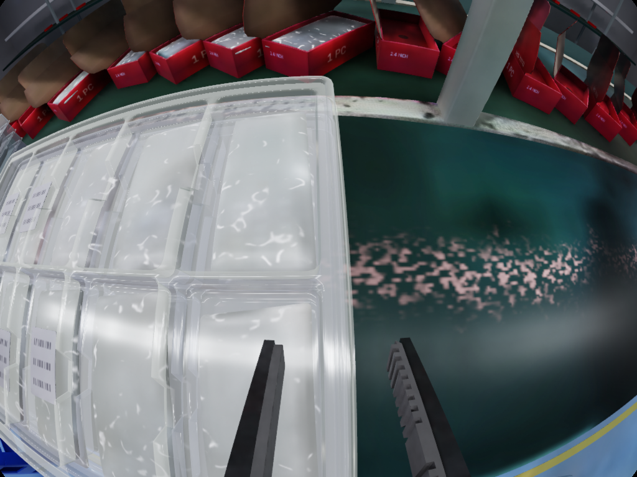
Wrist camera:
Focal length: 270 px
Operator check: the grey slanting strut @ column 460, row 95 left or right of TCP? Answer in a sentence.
The answer is right.
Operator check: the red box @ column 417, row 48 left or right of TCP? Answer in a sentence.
The answer is right.
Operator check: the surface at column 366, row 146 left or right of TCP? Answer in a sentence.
The answer is right.
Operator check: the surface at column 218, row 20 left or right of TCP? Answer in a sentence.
The answer is left.
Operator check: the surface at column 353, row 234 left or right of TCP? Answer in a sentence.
The answer is right.
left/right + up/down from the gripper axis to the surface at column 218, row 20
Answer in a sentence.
Go 0.137 m left and 0.245 m up.
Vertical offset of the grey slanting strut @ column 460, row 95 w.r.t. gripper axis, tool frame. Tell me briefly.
Approximately 0.122 m up.
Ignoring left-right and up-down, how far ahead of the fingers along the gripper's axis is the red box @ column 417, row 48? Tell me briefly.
About 0.234 m, forward only.
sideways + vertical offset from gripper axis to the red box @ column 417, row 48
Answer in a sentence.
You'd move 0.106 m right and 0.188 m up.
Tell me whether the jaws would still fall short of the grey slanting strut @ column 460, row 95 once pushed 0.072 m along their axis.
yes
